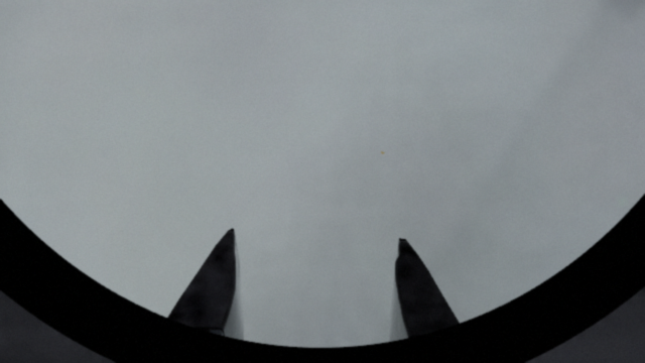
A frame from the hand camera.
1. Please report the distance between the fingertips and the spot at x=310, y=316. Answer in centimeters. Tell me briefly.
Around 18.8 centimetres to the spot at x=310, y=316.
2. Is the spot at x=351, y=244 beyond where the jaws end up after a 30 centimetres advance along their pointing direction? Answer yes or no.
no
3. How far is the spot at x=639, y=80 beyond where the jaws currently end, along the gripper axis (centimeters)? Tell me briefly.
18.9 centimetres from the fingertips.
4. how far sideways is the spot at x=351, y=244 from the tool tip
Answer in centimeters. Tell me briefly.
Around 1.6 centimetres to the right.
5. Check: the spot at x=639, y=80 lies to the left of the end effector? Answer yes or no.
no
